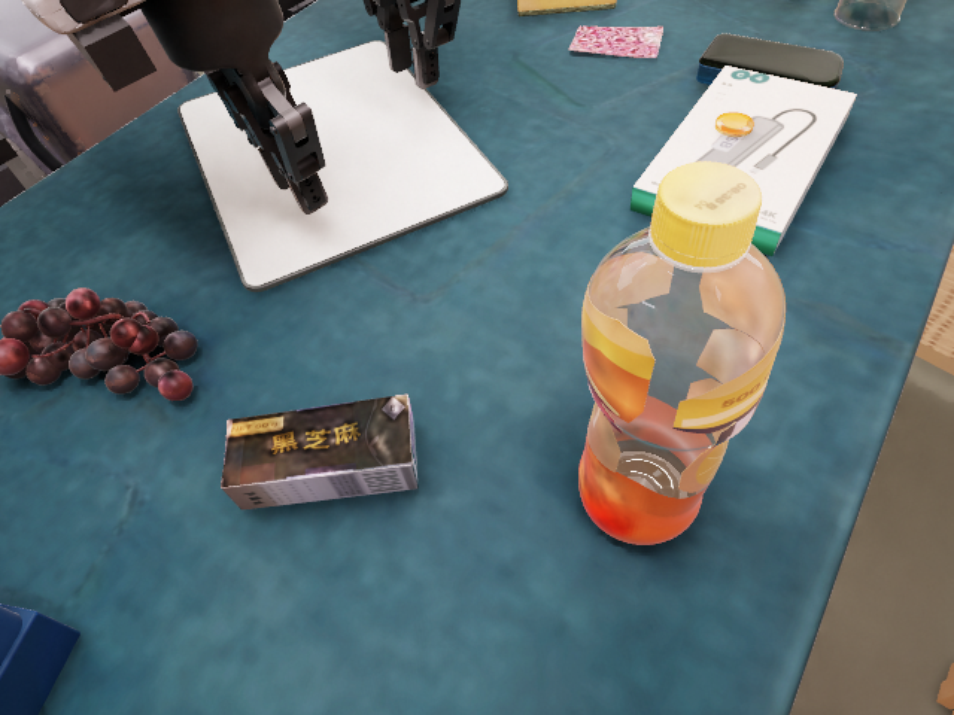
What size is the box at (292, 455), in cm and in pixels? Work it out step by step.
True size ≈ 10.8 cm
Endpoints: (223, 464), (415, 441)
Size in pixels = √((415 - 223)² + (464 - 441)²) = 193 px
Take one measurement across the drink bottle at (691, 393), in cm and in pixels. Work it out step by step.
True size ≈ 6.3 cm
Endpoints: (585, 374), (757, 405)
Size in pixels = √((757 - 585)² + (405 - 374)²) = 175 px
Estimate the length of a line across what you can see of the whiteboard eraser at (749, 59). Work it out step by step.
True size ≈ 12.1 cm
Endpoints: (699, 58), (843, 63)
Size in pixels = √((843 - 699)² + (63 - 58)²) = 144 px
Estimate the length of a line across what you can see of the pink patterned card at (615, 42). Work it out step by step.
True size ≈ 8.8 cm
Endpoints: (572, 42), (660, 42)
Size in pixels = 660 - 572 = 88 px
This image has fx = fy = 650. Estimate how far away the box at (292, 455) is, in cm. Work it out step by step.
Distance from the camera = focal length · true size / size in pixels = 650 · 10.8 / 193 = 36.4 cm
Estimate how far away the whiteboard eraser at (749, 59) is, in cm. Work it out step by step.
Distance from the camera = focal length · true size / size in pixels = 650 · 12.1 / 144 = 54.6 cm
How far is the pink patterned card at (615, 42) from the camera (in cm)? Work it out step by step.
Distance from the camera = focal length · true size / size in pixels = 650 · 8.8 / 88 = 65.0 cm
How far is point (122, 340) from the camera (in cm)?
42.3
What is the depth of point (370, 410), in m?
0.371
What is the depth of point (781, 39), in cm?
63.9
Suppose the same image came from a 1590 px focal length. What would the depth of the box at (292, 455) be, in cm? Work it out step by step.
Distance from the camera = focal length · true size / size in pixels = 1590 · 10.8 / 193 = 89.0 cm
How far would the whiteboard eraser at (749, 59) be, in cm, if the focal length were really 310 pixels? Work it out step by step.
Distance from the camera = focal length · true size / size in pixels = 310 · 12.1 / 144 = 26.0 cm
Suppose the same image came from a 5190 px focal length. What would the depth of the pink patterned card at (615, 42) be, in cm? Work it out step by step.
Distance from the camera = focal length · true size / size in pixels = 5190 · 8.8 / 88 = 519.0 cm
